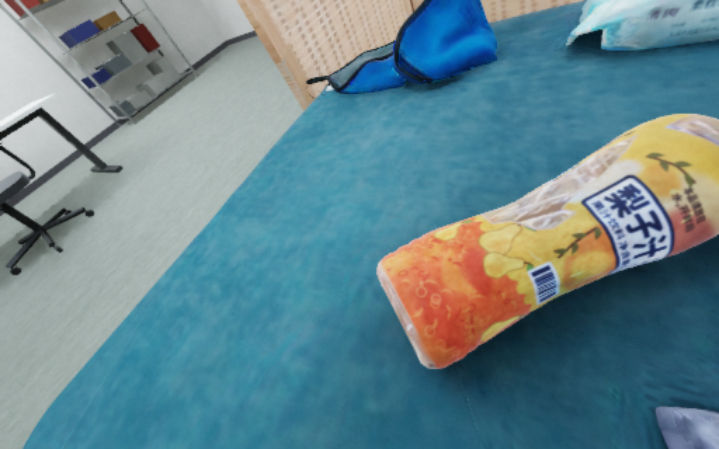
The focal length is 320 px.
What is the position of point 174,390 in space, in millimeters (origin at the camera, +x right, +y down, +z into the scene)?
(-138, 125, 243)

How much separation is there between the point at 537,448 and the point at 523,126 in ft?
0.824

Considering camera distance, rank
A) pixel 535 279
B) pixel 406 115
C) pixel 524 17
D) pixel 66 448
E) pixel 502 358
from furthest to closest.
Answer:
pixel 524 17 → pixel 406 115 → pixel 66 448 → pixel 502 358 → pixel 535 279

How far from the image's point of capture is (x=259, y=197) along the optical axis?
0.388 meters

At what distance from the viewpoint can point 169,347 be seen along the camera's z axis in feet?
0.904

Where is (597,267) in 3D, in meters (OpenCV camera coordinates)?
(0.109, 0.020, 0.149)

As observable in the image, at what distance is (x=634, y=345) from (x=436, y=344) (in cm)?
10.1

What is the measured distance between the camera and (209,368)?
24.5 centimetres

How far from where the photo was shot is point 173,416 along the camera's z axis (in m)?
0.229

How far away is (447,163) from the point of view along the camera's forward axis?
0.301 meters

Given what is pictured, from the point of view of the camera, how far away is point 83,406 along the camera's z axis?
26.7 cm

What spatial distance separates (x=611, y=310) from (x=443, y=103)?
0.278 m

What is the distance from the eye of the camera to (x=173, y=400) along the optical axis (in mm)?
237

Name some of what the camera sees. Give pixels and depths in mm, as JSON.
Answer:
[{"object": "blue cloth mask", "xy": [420, 59], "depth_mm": 396}, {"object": "orange drink bottle", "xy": [636, 209], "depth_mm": 146}]

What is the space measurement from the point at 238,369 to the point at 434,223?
7.21 inches

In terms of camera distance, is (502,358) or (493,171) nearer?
(502,358)

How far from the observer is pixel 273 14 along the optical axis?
0.528 m
